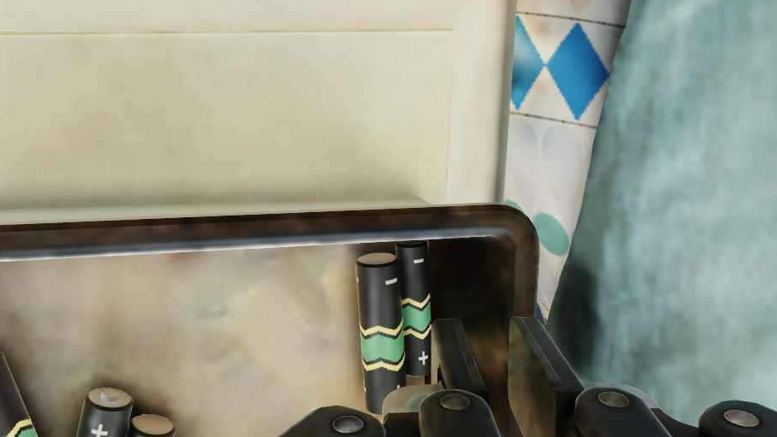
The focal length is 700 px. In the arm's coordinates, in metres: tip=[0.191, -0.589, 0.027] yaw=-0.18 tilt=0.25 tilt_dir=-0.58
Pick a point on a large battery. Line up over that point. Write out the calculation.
Large battery: at (376, 318)
Going straight down, the gripper lands at: (417, 270)
Offset right in the image ~ -0.014 m
Offset up in the image ~ -0.012 m
Image right, in the arm's axes = (cos(yaw), sin(yaw)) = (cos(-0.18), sin(-0.18)) = (0.984, -0.179)
Image up, in the arm's axes = (-sin(yaw), cos(yaw)) = (0.179, 0.984)
Move = offset right * image right + offset up * image up = -0.014 * (0.984, -0.179) + (-0.012) * (0.179, 0.984) = (-0.016, -0.009) m
Goal = tip + move = (0.191, -0.589) + (-0.016, -0.009) = (0.175, -0.598) m
Distance to move = sqrt((-0.016)**2 + (-0.009)**2) = 0.018 m
Lined up to begin with (within 0.02 m)? 0.018 < 0.02, so yes
